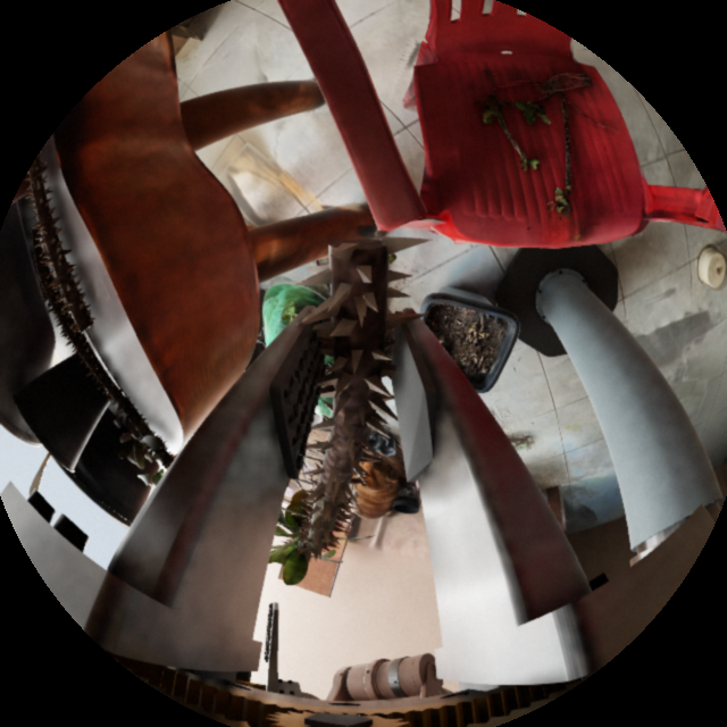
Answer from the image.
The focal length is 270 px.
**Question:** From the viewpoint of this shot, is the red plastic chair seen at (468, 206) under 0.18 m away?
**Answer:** No.

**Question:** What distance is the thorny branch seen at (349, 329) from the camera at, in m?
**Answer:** About 0.064 m.

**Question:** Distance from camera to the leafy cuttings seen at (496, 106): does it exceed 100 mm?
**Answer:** Yes.

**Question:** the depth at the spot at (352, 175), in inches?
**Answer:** About 27.3 in.

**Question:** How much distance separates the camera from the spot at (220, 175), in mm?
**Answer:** About 759 mm.

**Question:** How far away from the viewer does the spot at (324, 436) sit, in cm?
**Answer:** About 164.5 cm.

